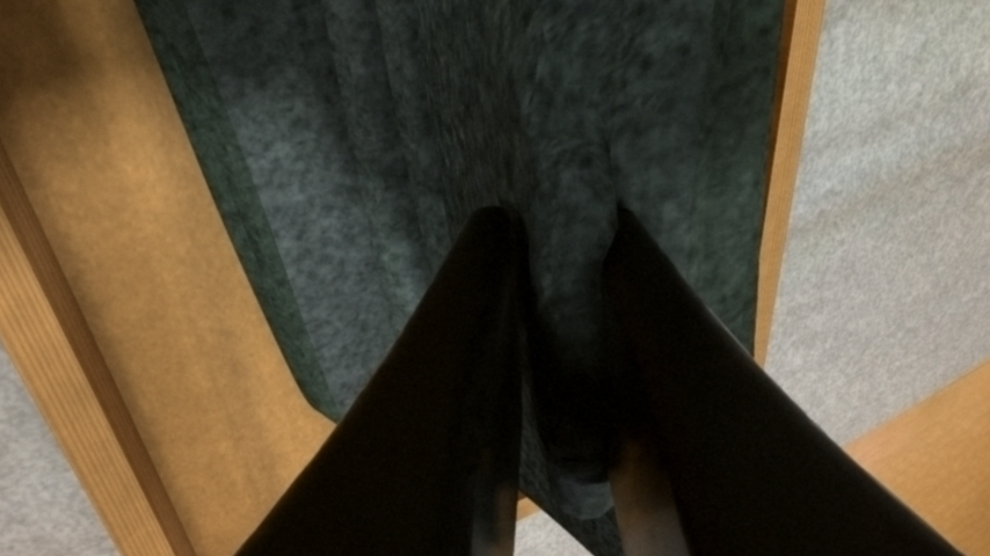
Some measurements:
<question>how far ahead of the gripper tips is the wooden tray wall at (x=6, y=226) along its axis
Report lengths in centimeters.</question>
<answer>about 2.3 cm</answer>
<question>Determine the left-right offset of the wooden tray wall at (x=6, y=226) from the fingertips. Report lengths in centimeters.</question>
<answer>left: 7.7 cm</answer>
